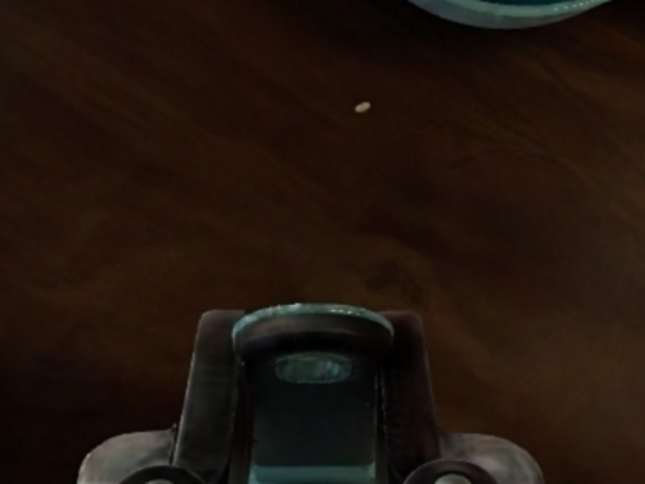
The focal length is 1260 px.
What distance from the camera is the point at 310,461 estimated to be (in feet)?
0.74

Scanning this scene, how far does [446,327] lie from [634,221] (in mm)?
56

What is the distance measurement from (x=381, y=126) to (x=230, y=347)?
16.1 cm

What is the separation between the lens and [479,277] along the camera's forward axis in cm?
32.4

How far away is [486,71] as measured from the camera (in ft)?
1.08

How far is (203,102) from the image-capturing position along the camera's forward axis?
1.072ft

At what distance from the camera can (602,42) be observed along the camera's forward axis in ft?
1.08

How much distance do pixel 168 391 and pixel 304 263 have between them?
47mm

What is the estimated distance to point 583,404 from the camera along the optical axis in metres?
0.32

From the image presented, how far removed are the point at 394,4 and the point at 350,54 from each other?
1.8cm

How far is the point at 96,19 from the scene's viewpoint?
0.33 meters

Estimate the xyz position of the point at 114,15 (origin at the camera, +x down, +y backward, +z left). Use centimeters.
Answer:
(-5.9, -32.8, 5.4)

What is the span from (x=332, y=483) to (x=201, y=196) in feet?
0.34

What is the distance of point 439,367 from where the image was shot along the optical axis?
32.2cm

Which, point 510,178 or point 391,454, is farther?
point 510,178

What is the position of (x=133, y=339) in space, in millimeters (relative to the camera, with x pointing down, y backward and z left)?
(25, -322, 48)

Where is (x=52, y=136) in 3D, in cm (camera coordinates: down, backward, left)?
(-2.7, -32.6, 6.9)

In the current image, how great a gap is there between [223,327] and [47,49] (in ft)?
0.56

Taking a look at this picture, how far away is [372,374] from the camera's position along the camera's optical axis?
178mm

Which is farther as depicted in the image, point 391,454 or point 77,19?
point 77,19
